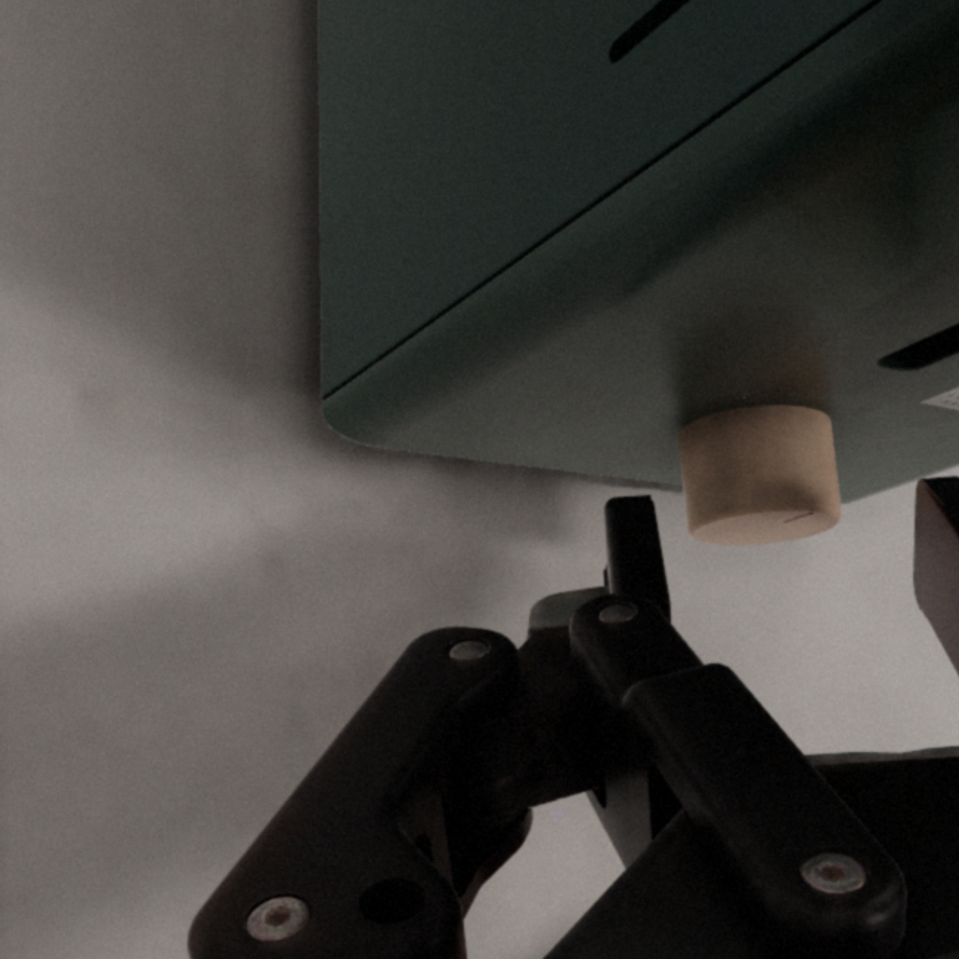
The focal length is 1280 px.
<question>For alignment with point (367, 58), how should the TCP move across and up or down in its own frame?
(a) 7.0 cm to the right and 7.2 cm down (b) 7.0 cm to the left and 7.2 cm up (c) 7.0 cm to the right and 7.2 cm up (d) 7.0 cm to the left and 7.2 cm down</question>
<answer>b</answer>
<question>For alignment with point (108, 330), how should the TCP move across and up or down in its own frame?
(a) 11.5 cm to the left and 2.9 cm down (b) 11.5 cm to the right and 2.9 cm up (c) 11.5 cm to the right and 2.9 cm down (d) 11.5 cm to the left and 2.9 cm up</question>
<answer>d</answer>
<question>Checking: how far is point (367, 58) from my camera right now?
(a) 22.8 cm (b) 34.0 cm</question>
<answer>a</answer>
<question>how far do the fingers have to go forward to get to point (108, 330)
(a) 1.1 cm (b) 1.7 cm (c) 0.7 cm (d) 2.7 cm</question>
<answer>d</answer>
